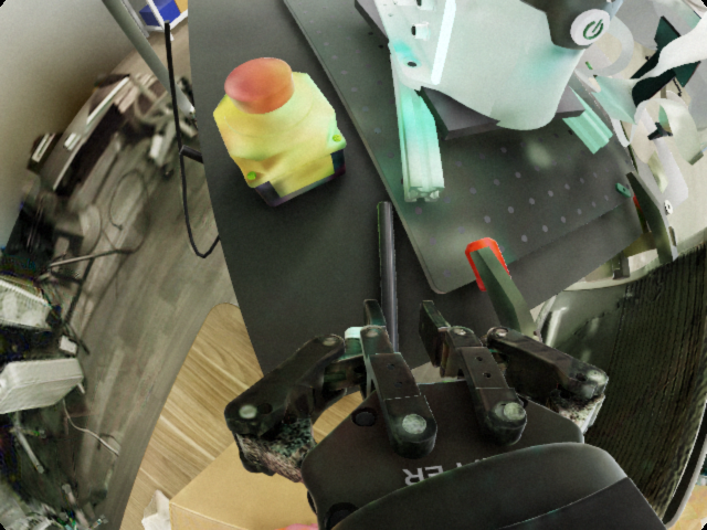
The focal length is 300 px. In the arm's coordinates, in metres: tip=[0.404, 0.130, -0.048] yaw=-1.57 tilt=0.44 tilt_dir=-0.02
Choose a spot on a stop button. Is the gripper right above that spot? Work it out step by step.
Stop button: at (254, 116)
Spot straight below the gripper: (390, 318)
Gap right in the image ~ -0.085 m
Gap up in the image ~ 0.127 m
Image right, in the arm's axes = (cos(yaw), sin(yaw)) = (cos(-1.57), sin(-1.57)) = (0.001, -1.000)
Image up, in the arm's axes = (-sin(yaw), cos(yaw)) = (1.000, 0.001)
Move = gap right * image right + gap up * image up = -0.085 * (0.001, -1.000) + 0.127 * (1.000, 0.001) = (0.127, 0.085) m
Goal = tip + move = (0.404, 0.130) + (0.127, 0.085) = (0.531, 0.215) m
Length of the move = sqrt(0.127**2 + 0.085**2) = 0.153 m
Lined up (within 0.02 m)? 0.153 >= 0.02, so no
